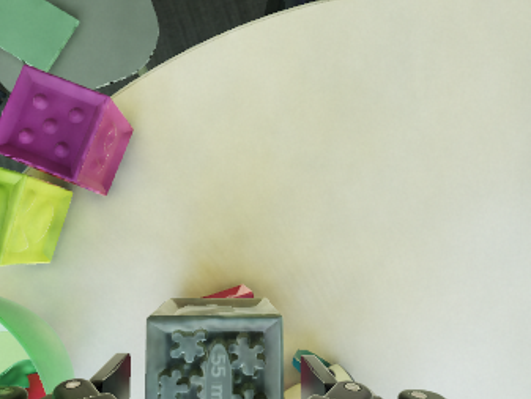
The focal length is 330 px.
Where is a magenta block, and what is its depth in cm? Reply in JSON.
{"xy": [66, 117], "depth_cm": 19.7}
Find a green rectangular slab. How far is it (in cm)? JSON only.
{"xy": [21, 37], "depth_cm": 89.2}
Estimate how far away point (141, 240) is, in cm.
24.4
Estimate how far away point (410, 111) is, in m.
0.249
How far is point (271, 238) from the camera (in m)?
0.244
